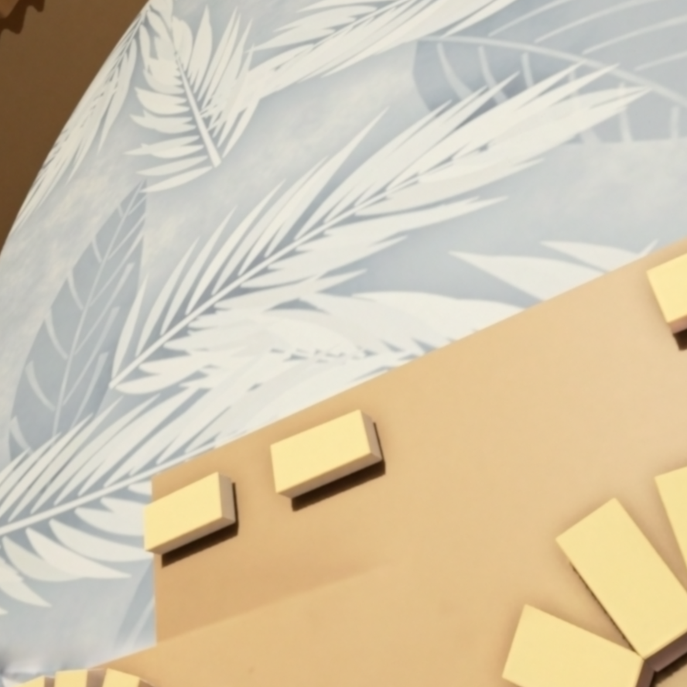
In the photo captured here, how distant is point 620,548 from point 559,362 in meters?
0.033

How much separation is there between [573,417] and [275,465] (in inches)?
2.11

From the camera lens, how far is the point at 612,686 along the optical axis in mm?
100

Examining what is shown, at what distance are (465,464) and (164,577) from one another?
6.7 cm

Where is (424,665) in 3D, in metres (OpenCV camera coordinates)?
(0.012, 0.049, 0.120)

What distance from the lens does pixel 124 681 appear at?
14.3 centimetres

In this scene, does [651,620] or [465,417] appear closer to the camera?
[651,620]

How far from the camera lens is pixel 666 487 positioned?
0.106 m

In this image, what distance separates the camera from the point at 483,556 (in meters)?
0.121

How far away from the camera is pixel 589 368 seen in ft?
0.408

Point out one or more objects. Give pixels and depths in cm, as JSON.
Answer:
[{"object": "yellow tile", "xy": [635, 600], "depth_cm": 10.2}]

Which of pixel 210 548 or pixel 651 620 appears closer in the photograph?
pixel 651 620

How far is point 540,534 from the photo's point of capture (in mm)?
118

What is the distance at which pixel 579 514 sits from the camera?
116 millimetres

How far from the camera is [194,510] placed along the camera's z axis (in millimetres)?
150

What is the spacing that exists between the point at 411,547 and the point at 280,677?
3.2 centimetres

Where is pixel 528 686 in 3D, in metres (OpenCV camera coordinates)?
(0.025, 0.046, 0.105)

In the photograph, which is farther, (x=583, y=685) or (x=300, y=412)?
(x=300, y=412)
